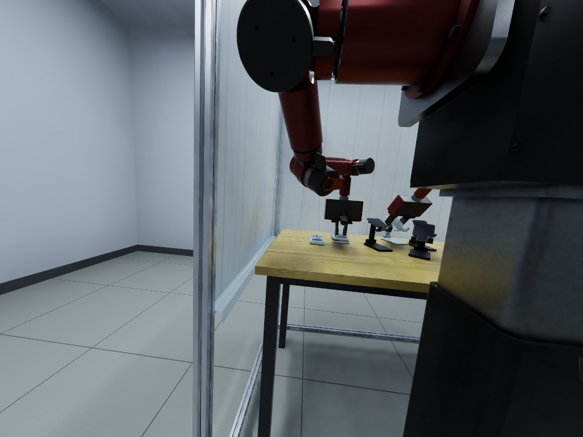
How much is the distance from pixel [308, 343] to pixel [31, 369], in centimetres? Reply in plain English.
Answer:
Pixel [308, 343] and pixel [31, 369] are 141.9 centimetres apart.
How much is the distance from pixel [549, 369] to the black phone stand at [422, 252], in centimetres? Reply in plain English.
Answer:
Pixel [549, 369] and the black phone stand at [422, 252] are 55.8 centimetres apart.
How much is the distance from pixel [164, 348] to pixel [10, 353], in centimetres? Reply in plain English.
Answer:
Pixel [164, 348] and pixel [10, 353] are 76.0 centimetres apart.
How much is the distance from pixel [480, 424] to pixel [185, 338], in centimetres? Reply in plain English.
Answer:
Pixel [480, 424] and pixel [185, 338] are 137.1 centimetres apart.
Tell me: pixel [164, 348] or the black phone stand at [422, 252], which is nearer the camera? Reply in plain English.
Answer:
Between pixel [164, 348] and the black phone stand at [422, 252], the one that comes first in depth is the black phone stand at [422, 252].
